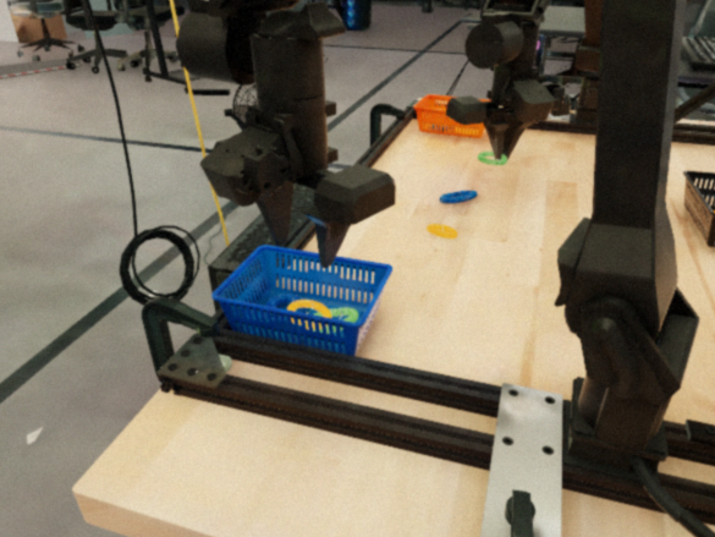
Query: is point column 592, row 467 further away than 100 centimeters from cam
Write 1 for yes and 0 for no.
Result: 0
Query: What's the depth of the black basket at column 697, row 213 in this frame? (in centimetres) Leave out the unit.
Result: 77
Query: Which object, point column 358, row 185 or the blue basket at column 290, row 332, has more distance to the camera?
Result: blue basket at column 290, row 332
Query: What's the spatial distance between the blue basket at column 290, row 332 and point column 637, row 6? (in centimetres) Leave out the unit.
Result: 38
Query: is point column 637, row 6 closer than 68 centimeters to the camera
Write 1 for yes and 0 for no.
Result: 1
